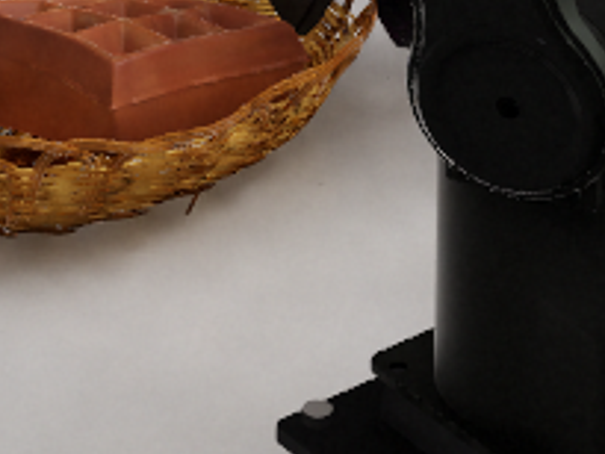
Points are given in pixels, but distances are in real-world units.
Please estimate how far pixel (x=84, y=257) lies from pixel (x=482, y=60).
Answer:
32 centimeters
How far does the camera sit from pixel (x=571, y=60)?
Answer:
171 centimeters
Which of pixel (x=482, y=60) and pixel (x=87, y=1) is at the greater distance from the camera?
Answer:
pixel (x=87, y=1)
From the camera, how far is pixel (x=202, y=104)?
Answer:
202 centimeters
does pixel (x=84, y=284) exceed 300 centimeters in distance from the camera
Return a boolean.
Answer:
false
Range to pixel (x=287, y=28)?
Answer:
204 centimeters
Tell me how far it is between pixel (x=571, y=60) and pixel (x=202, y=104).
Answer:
33 centimeters
